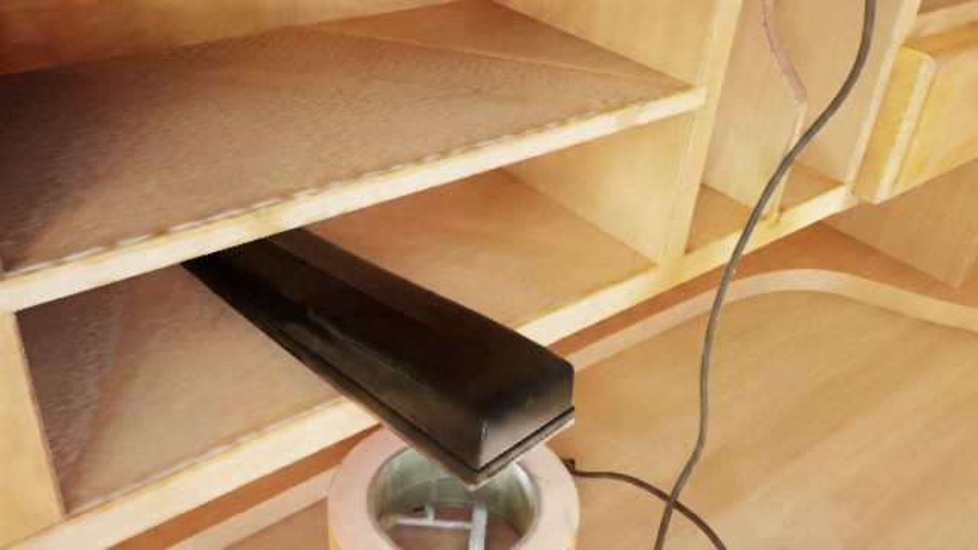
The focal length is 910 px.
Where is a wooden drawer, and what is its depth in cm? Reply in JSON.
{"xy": [913, 113], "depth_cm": 45.4}
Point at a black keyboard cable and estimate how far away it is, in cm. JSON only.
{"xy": [772, 185], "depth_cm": 33.9}
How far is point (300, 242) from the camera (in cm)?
36.9
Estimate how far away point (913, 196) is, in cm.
67.7
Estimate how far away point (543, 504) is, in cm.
42.2
